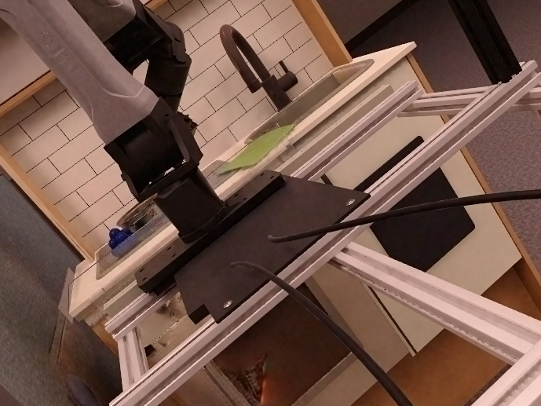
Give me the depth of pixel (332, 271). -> 89.9 cm
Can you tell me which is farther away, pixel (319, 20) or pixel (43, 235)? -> pixel (43, 235)
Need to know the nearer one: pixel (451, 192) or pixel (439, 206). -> pixel (439, 206)
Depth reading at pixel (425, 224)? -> 94.1 cm
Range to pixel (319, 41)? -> 112.2 cm
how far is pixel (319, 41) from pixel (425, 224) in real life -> 43.3 cm
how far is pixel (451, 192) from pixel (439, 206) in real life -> 71.7 cm
